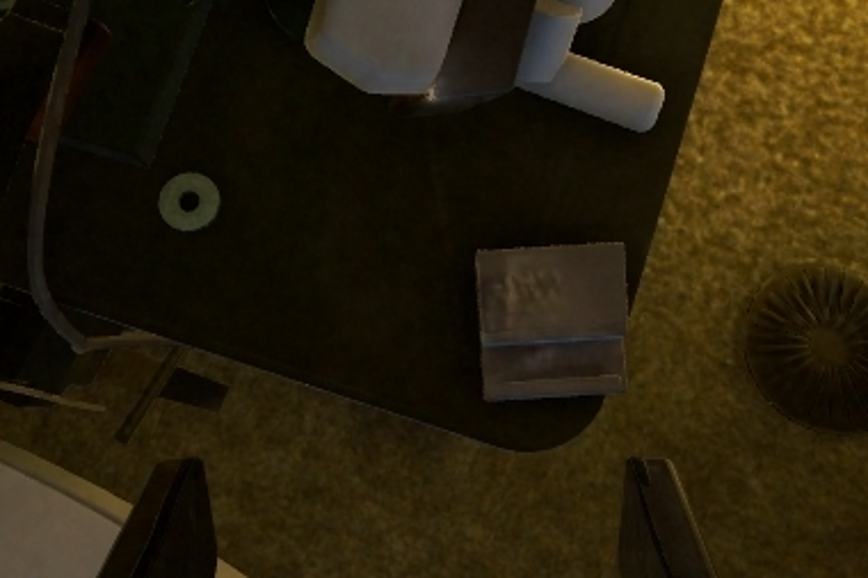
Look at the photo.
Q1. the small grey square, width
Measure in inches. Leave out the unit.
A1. 1.7

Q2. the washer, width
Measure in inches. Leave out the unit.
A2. 0.7

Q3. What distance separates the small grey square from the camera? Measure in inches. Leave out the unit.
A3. 9.6

